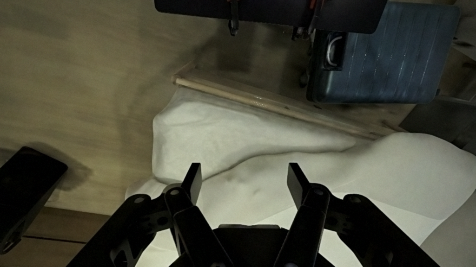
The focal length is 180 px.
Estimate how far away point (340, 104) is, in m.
1.45
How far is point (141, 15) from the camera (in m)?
1.10
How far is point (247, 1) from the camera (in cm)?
47.3
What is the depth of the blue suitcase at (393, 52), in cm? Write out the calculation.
Actual size: about 70.8 cm
Endpoints: (312, 52), (448, 52)
Size in the image = 448 - 312 = 136 px
Depth = focal length * actual size / size in the image = 180 * 70.8 / 136 = 93.7 cm
